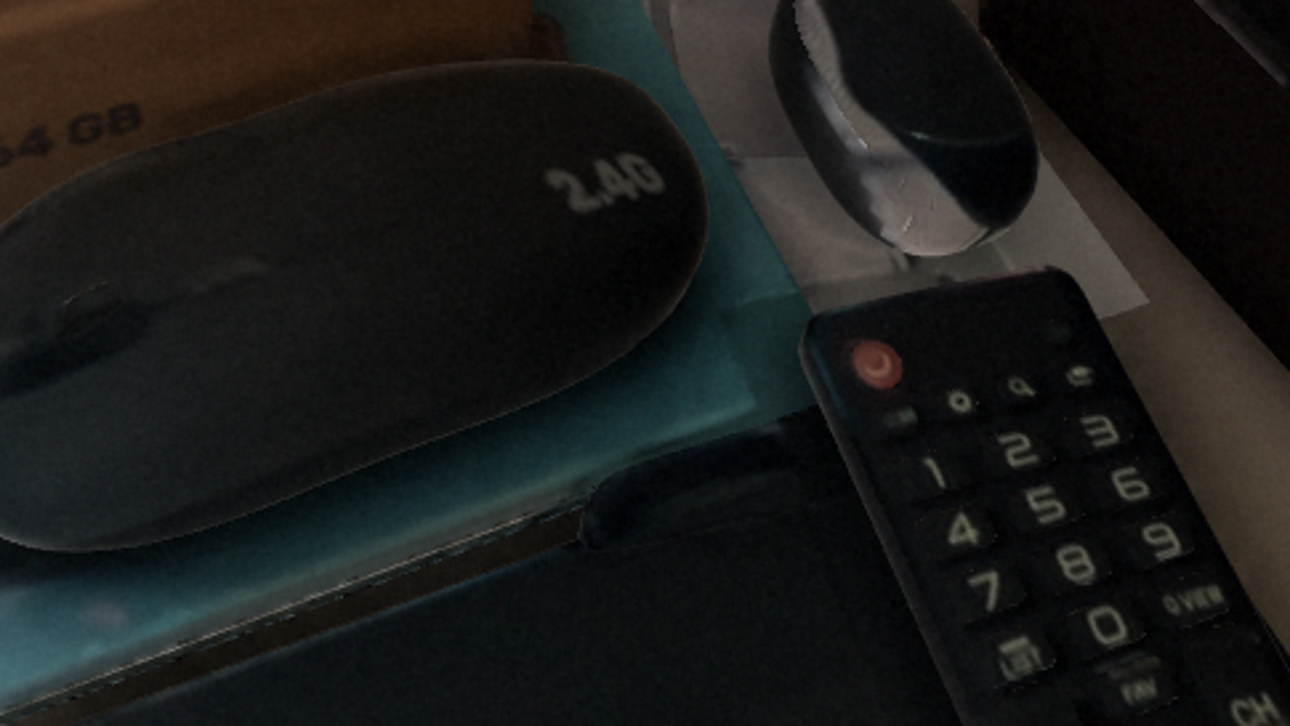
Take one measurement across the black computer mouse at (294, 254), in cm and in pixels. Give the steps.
True span ≈ 5.1 cm
Edges: (249, 117), (365, 465)
Apparent span = √((365 − 249)² + (465 − 117)²) = 367 px
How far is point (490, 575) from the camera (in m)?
0.16
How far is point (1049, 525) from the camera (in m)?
0.16
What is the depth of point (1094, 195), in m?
0.23
